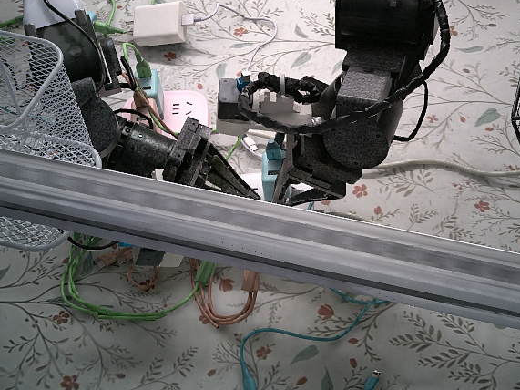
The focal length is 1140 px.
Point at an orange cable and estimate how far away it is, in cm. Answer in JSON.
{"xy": [249, 282], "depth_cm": 110.5}
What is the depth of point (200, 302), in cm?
114.5
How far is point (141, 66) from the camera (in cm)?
121.4
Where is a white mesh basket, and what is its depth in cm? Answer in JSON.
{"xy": [43, 87], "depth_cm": 71.1}
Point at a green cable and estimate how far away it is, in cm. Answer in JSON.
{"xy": [202, 275], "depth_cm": 115.1}
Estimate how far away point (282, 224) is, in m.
0.631
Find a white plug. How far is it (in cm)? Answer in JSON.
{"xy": [148, 33], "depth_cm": 134.1}
